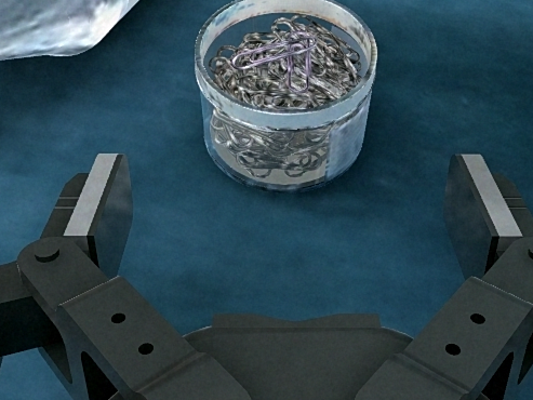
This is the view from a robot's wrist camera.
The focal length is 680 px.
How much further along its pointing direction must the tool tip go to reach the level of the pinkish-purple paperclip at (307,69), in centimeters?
3.8
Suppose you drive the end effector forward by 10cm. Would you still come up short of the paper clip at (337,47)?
no
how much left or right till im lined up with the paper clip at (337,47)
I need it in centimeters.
1.7 right
